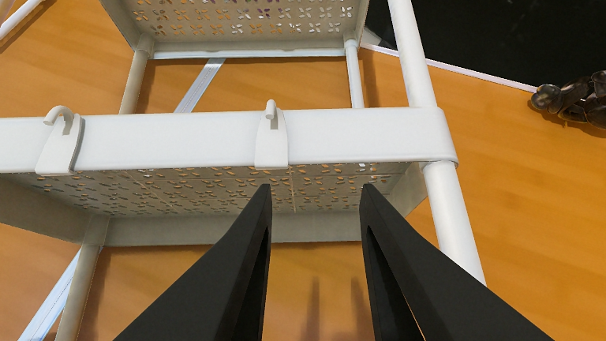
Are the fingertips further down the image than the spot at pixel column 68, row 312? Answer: No.
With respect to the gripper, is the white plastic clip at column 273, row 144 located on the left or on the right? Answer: Left.
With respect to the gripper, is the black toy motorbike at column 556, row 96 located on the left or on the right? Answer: Right.
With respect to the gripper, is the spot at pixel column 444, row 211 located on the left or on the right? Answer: Right.
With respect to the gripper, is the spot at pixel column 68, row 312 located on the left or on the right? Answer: Left.
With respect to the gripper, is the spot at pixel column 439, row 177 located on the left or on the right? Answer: Right.
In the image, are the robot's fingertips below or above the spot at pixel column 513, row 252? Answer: Above.
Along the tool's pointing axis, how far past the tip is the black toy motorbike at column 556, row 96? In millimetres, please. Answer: 259 mm.
